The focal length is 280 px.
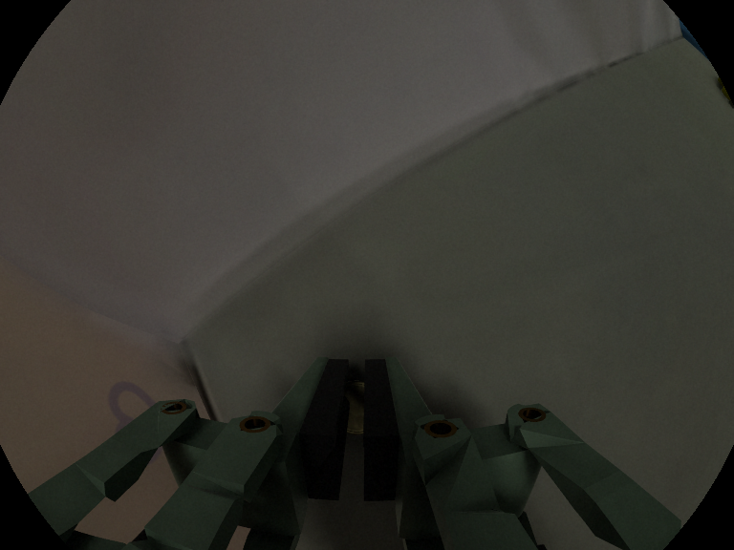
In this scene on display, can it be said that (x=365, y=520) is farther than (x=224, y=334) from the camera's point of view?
No

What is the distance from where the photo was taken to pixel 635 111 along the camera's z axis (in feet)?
0.375

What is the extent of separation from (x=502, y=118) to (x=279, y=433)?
0.177 metres

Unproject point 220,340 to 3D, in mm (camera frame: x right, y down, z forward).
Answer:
(-79, 35, 133)

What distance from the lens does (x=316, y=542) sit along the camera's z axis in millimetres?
96

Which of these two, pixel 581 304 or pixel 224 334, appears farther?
pixel 224 334

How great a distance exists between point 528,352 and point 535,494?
0.072m

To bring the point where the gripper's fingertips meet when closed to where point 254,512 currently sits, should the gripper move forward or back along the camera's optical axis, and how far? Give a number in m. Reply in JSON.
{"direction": "back", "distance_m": 0.059}

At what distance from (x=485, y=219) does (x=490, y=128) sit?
0.059 metres

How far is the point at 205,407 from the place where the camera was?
126 millimetres

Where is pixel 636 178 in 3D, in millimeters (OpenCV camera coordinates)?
(166, -60, 106)

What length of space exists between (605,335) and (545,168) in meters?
0.091

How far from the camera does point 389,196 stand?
133mm

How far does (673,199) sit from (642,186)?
0.107 feet

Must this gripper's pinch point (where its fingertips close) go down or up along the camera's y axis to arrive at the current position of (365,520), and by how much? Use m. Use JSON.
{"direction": "down", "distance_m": 0.076}

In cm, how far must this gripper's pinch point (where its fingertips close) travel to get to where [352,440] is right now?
3.4

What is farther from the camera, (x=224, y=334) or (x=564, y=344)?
(x=224, y=334)

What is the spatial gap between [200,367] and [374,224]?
12.4cm

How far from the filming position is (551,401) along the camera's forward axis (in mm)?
95

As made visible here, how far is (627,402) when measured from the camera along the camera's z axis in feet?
0.274

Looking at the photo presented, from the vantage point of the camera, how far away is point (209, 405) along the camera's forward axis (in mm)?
126

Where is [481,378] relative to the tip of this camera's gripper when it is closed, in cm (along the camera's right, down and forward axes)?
(5.2, 0.2, 0.7)

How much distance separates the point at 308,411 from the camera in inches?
2.39

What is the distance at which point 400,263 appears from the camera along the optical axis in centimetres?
12.4

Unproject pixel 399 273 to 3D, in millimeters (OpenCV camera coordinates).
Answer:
(14, -1, 123)
